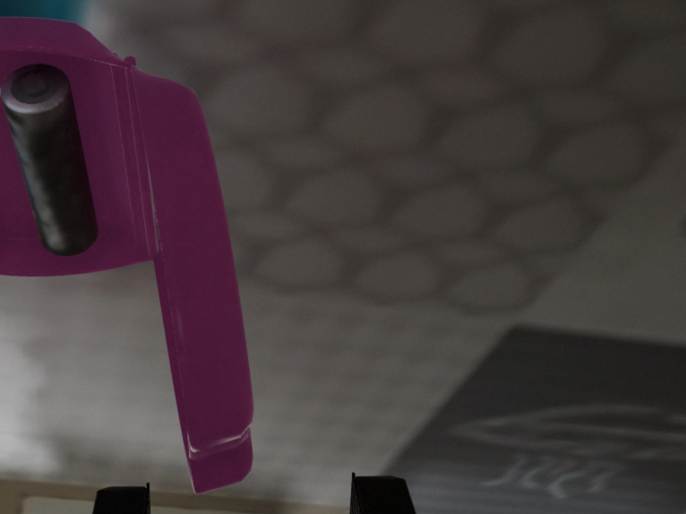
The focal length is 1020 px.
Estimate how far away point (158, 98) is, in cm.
17.7
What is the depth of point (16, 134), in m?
0.199
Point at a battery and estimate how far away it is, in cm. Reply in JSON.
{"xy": [56, 215], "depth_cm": 21.7}
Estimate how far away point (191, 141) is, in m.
0.170
